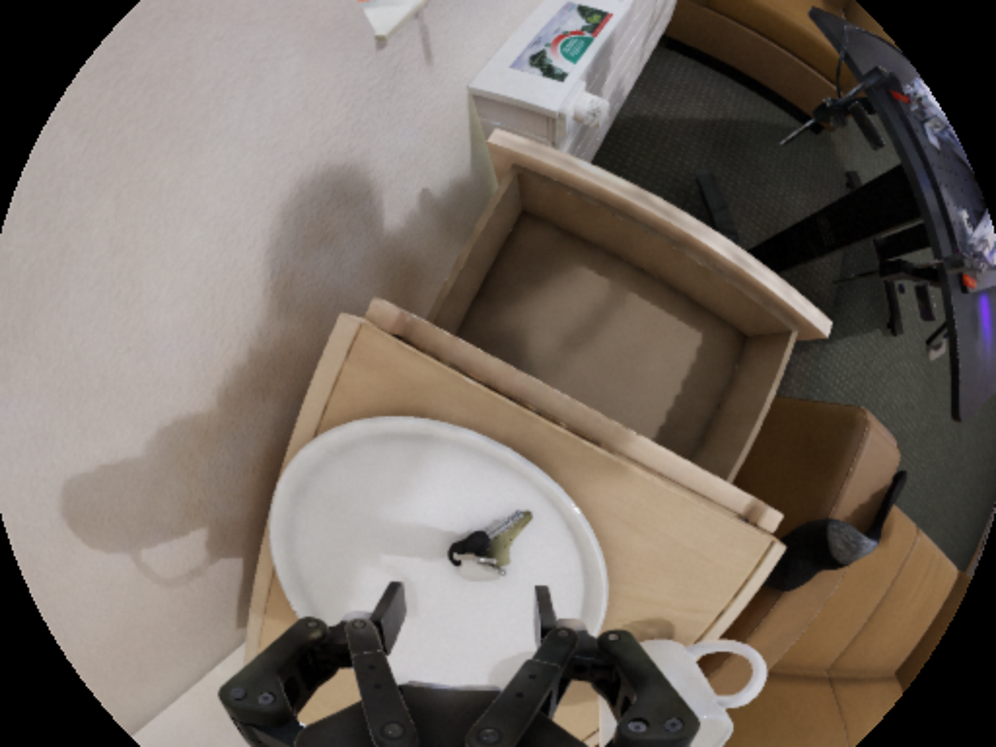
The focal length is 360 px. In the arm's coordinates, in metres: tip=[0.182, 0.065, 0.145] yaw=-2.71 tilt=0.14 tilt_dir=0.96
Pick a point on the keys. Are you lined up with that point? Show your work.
Keys: pixel (491, 549)
Going straight down, the gripper lands at: (484, 549)
Error right in the image ≈ 0.003 m
Error up in the image ≈ -0.005 m
Image right, in the arm's axes = (cos(yaw), sin(yaw)) = (cos(-2.71), sin(-2.71)) = (-0.908, -0.418)
Image up, in the arm's axes = (-sin(yaw), cos(yaw)) = (0.418, -0.908)
Move = error right × image right + error up × image up = 0.003 × (-0.908, -0.418) + (-0.005) × (0.418, -0.908) = (-0.005, 0.003) m
Goal = tip + move = (0.182, 0.065) + (-0.005, 0.003) = (0.177, 0.068) m
Length of the move = √((-0.005)² + 0.003²) = 0.006 m
Lined up (within 0.02 m)? 0.006 < 0.02, so yes
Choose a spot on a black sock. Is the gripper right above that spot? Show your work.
Black sock: pixel (788, 574)
Going straight down, the gripper lands at: (484, 549)
Error right in the image ≈ 0.289 m
Error up in the image ≈ -0.086 m
Image right, in the arm's axes = (cos(yaw), sin(yaw)) = (cos(-2.71), sin(-2.71)) = (-0.908, -0.418)
Image up, in the arm's axes = (-sin(yaw), cos(yaw)) = (0.418, -0.908)
Move = error right × image right + error up × image up = 0.289 × (-0.908, -0.418) + (-0.086) × (0.418, -0.908) = (-0.298, -0.043) m
Goal = tip + move = (0.182, 0.065) + (-0.298, -0.043) = (-0.116, 0.022) m
Length of the move = √((-0.298)² + (-0.043)²) = 0.301 m
Lined up (within 0.02 m)? 0.301 ≥ 0.02, so no
